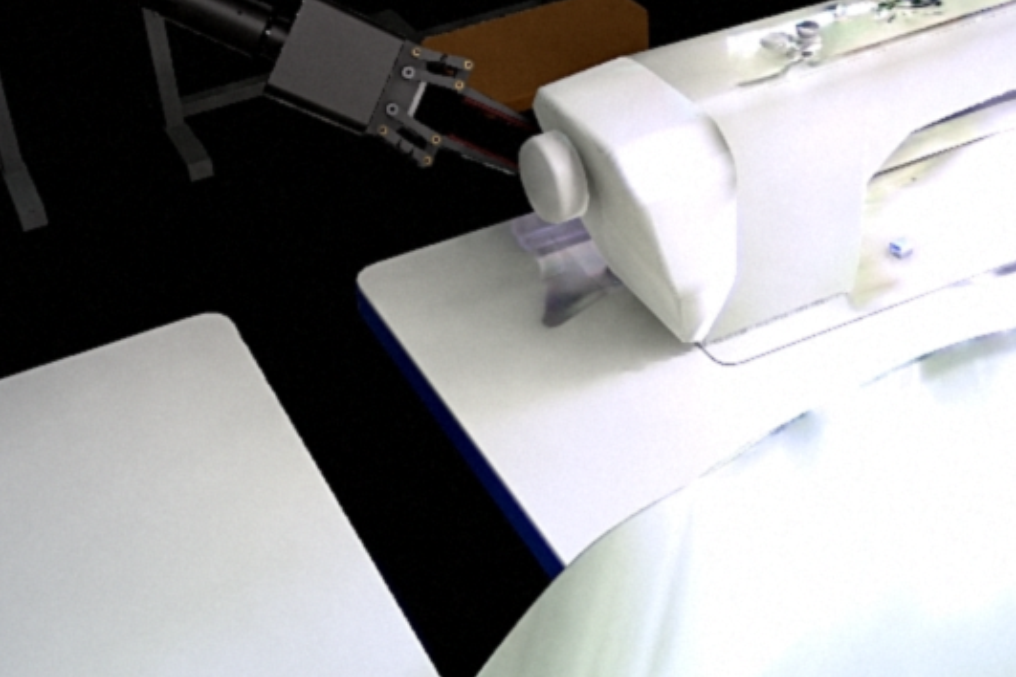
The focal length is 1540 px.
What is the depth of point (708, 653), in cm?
77.3
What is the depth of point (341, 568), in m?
1.125
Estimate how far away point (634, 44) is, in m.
2.496
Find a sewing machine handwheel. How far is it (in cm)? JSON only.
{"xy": [567, 188], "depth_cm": 119.3}
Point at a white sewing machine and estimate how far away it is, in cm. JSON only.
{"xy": [720, 209], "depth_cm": 117.3}
